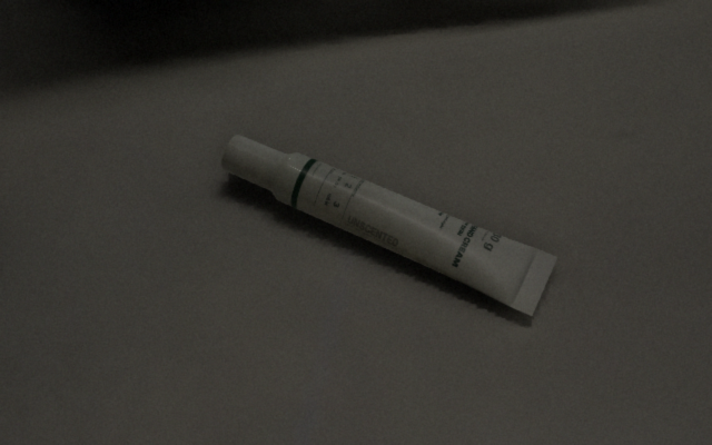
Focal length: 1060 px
i need the depth for the white tube seen at [451, 243]
42.5 cm
Checking: how far is the point at [305, 183] from the white tube seen at [451, 243]?
6.4 cm
Find the real distance, not the image one, between the point at [435, 197] and the point at [279, 8].
14.7 cm
What's the z-distance of the point at [435, 197] from the camera?
46.2 cm
